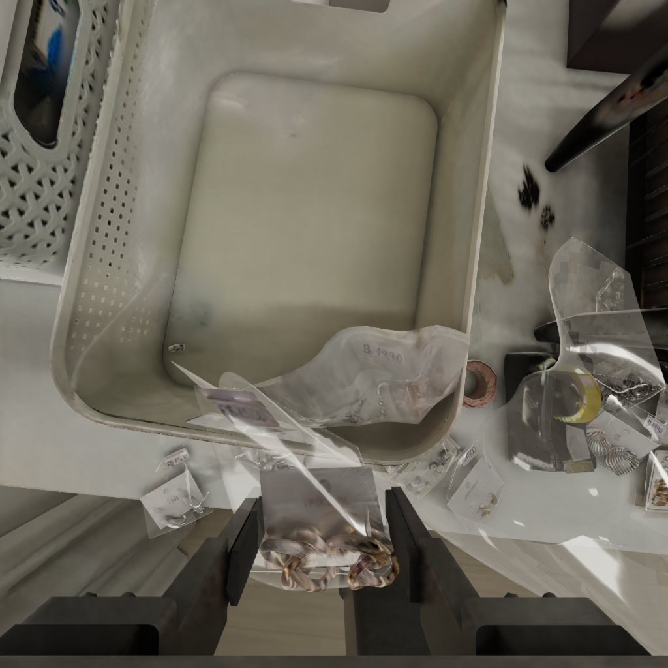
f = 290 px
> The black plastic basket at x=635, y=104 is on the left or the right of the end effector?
right
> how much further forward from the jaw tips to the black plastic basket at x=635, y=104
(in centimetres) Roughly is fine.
8 centimetres
